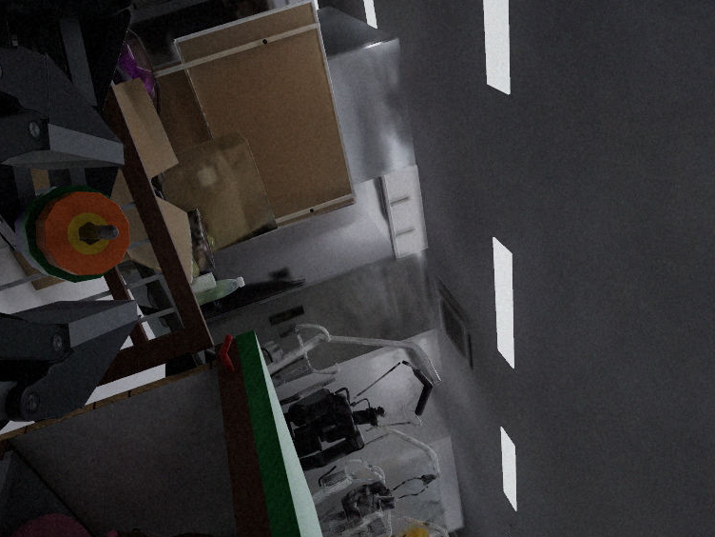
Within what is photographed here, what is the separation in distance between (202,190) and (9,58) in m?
1.855

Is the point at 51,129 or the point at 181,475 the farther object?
the point at 181,475

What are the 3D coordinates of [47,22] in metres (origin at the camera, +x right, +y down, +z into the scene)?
(-0.122, -0.096, 0.203)

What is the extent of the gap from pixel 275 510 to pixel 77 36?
0.704ft

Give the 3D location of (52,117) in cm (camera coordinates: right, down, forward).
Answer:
(-7.3, -3.6, 12.3)

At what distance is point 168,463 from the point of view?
13.85 inches

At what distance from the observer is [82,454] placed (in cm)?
32.6

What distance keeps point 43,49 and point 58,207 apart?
0.231ft

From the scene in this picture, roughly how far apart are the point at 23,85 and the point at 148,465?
29.9 cm

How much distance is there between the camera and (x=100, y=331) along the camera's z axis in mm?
139

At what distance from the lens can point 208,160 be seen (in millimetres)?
1831

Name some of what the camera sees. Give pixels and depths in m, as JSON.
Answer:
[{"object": "orange disc", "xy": [72, 208], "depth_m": 0.184}]

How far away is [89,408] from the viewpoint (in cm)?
31.1

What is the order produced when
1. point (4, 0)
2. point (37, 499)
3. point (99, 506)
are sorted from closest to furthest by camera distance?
point (4, 0) → point (37, 499) → point (99, 506)

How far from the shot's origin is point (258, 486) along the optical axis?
0.235 metres

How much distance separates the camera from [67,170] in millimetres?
212

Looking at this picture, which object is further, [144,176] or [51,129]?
[144,176]

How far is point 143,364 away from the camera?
1.036 ft
